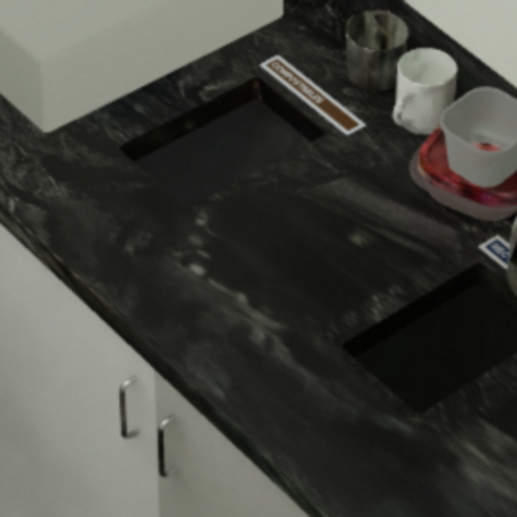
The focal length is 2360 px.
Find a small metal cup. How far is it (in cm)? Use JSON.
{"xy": [389, 37], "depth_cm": 325.0}
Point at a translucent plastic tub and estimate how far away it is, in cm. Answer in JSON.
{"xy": [475, 113], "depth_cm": 307.1}
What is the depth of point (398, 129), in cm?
317.5
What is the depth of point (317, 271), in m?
2.977
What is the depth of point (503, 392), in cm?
287.1
